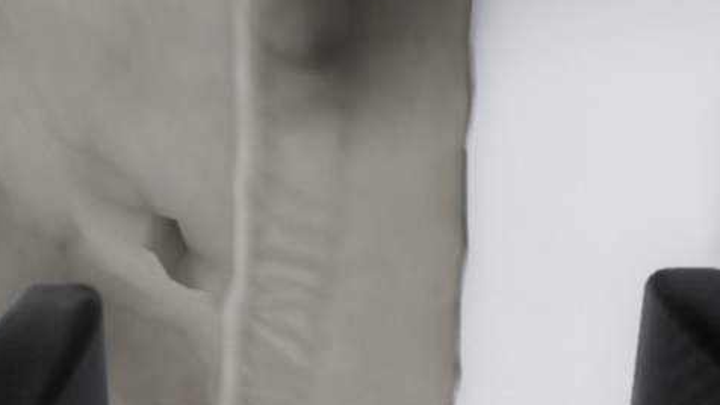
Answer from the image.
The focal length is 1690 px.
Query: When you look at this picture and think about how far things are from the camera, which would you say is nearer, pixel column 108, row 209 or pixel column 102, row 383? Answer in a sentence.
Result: It looks like pixel column 102, row 383 is nearer.
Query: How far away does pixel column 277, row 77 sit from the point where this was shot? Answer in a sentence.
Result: The depth is 5.5in.
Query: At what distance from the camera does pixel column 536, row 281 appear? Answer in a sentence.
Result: It's 5.7in away.
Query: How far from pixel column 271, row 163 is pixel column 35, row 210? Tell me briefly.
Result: Roughly 1.2in in a straight line.
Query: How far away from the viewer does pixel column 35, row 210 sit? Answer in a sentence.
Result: Its depth is about 6.4in.
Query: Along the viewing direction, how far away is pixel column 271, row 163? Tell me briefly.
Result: Somewhere near 5.7in.
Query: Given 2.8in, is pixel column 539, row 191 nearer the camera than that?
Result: No
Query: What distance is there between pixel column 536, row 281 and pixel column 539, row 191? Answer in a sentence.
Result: My estimate is 0.3in.
